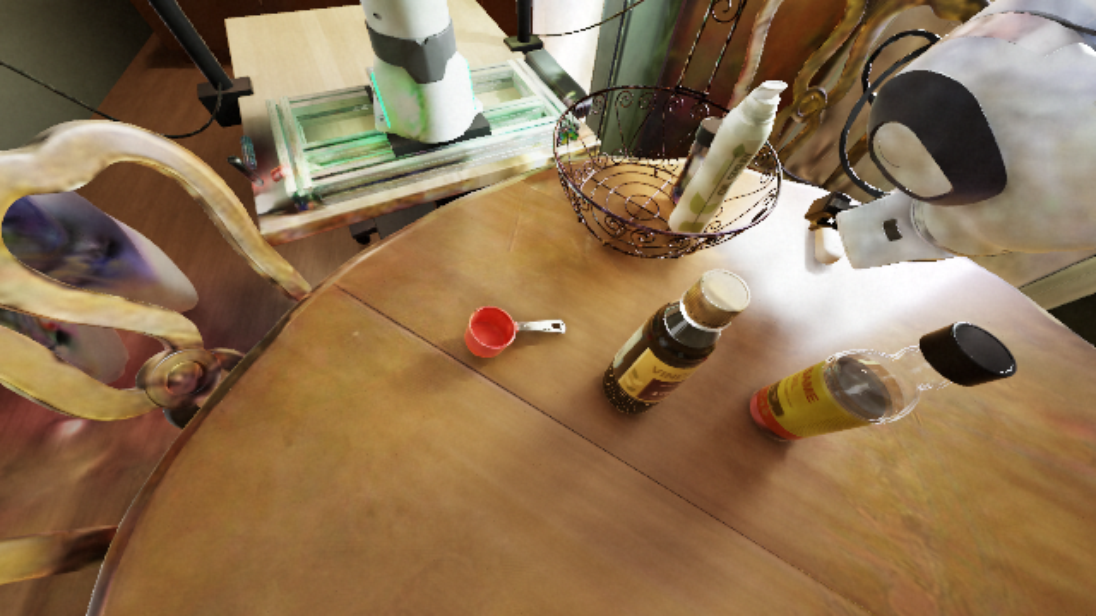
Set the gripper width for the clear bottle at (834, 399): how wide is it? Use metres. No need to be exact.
I'd estimate 0.06 m.

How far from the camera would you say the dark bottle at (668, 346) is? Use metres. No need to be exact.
The camera is 0.25 m from the dark bottle at (668, 346).

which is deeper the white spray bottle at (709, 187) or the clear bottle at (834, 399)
That would be the white spray bottle.

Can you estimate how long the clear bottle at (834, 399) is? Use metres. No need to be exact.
Around 0.17 m, longest side.

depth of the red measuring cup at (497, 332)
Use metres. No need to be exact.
I'd estimate 0.41 m.

